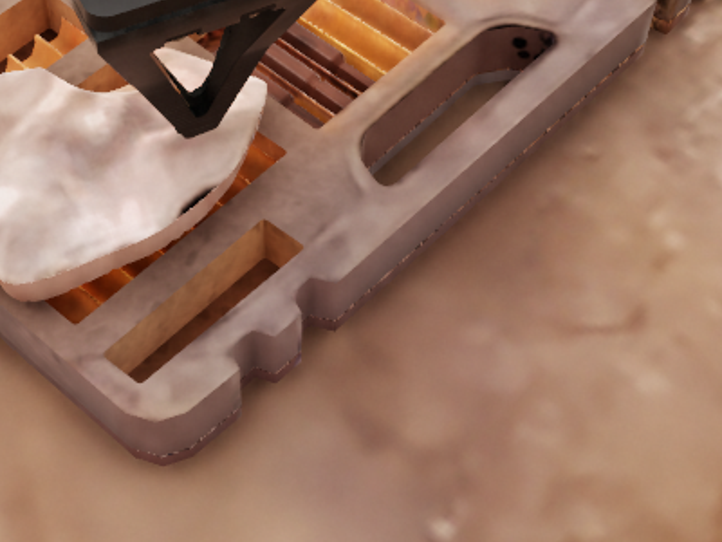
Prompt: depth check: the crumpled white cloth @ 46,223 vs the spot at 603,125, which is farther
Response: the spot at 603,125

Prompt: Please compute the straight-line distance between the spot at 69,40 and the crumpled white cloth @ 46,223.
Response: 122 millimetres

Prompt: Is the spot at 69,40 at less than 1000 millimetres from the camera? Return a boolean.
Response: true

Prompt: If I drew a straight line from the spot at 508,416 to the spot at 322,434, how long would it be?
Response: 61 millimetres

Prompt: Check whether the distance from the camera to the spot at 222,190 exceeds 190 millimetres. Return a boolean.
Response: true

